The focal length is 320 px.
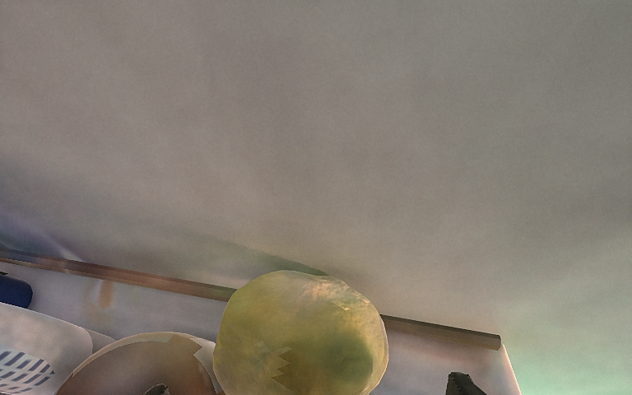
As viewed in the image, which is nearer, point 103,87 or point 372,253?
point 103,87

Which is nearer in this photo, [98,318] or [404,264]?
[404,264]

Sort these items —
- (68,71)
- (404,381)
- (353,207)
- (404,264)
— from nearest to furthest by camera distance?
(68,71) < (353,207) < (404,264) < (404,381)

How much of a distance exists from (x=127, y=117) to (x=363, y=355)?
0.09 meters

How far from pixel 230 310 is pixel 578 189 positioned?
0.311 feet

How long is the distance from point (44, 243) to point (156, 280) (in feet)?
0.17

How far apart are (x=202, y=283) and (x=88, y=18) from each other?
127mm

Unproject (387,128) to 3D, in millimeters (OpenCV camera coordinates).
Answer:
(13, -13, 61)

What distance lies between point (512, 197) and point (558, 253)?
0.03 meters

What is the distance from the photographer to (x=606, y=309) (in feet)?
0.35

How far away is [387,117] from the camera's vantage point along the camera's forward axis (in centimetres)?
5.9

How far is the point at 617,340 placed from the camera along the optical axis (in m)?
0.13

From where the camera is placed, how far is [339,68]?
5.2 cm

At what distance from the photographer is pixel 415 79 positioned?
0.05 meters

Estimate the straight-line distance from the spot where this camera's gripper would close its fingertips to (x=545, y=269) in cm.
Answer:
7.6

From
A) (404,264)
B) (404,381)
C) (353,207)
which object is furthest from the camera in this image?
(404,381)

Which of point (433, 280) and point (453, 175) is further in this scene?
point (433, 280)

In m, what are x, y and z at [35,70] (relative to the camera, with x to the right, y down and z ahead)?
(-0.055, -0.025, 0.064)

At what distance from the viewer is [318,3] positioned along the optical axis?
1.77 inches

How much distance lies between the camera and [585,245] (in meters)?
0.08

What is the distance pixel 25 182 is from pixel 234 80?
9.2 centimetres

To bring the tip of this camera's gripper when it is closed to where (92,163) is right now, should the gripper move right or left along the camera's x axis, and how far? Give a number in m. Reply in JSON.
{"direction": "left", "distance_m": 0.059}

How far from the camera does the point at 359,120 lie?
0.06 m

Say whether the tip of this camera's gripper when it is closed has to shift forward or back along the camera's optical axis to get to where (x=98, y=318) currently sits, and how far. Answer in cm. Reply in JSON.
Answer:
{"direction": "forward", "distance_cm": 7.9}

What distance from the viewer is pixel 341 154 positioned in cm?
6.8

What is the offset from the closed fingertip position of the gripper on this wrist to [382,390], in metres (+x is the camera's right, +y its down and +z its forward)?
(0.033, 0.037, 0.063)

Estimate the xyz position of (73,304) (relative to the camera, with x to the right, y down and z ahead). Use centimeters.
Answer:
(-13.1, 5.8, 17.4)
